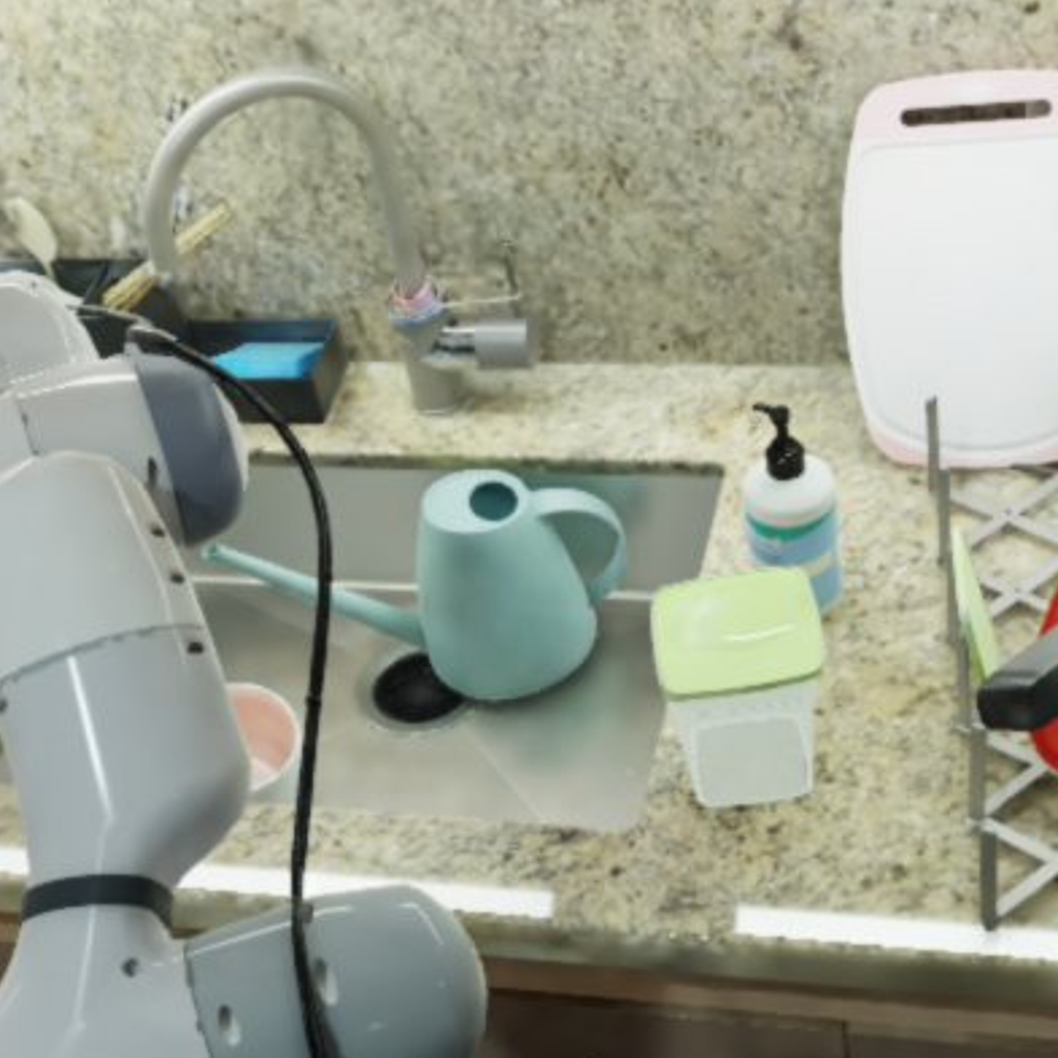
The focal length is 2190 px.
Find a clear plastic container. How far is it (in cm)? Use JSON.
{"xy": [775, 724], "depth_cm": 144.3}
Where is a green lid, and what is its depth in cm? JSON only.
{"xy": [713, 657], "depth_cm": 143.1}
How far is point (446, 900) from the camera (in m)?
1.495
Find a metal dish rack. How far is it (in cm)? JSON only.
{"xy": [943, 487], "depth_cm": 158.2}
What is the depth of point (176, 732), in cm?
101.8
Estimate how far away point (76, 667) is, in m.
1.015
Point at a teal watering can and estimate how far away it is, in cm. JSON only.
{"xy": [479, 560], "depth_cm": 174.7}
